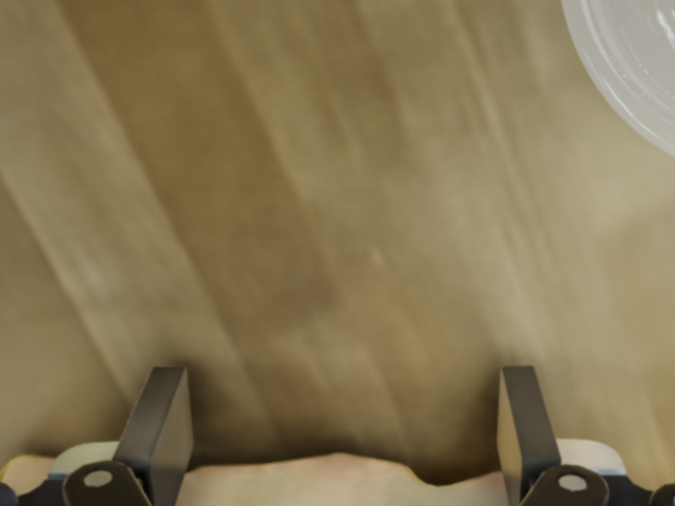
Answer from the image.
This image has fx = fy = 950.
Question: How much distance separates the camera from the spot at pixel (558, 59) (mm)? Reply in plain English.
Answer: In this image, the depth of the spot at pixel (558, 59) is roughly 187mm.

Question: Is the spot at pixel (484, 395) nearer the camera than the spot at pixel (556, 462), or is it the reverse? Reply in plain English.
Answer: Looking at the spot at pixel (484, 395) and the spot at pixel (556, 462), what sits nearer the lens is the spot at pixel (556, 462).

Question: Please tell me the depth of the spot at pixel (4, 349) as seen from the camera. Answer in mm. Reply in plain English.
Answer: The estimated depth of the spot at pixel (4, 349) from the camera is 210mm.

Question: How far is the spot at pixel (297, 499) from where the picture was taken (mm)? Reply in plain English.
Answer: By my estimate, the spot at pixel (297, 499) is 199mm from the camera.

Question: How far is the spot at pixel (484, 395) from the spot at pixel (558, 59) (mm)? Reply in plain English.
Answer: A straight line from the spot at pixel (484, 395) to the spot at pixel (558, 59) would be 76mm long.

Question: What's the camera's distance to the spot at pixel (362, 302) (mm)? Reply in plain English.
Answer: From where the picture was taken, the spot at pixel (362, 302) is about 205mm away.

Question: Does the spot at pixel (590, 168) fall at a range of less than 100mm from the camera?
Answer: No.

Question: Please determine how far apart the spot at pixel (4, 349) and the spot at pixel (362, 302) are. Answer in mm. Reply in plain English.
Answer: The spot at pixel (4, 349) and the spot at pixel (362, 302) are 79mm apart.

